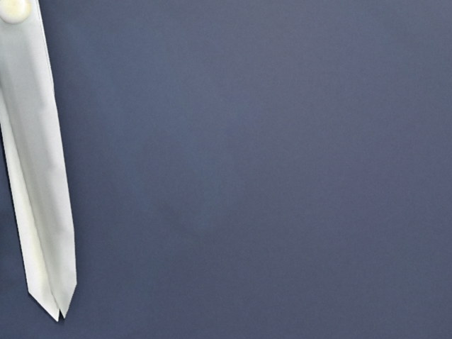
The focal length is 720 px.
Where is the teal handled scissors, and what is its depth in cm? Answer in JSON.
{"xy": [12, 26], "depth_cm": 26.2}
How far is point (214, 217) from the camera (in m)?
0.253
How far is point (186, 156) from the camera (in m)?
0.258
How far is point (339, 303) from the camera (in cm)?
24.7
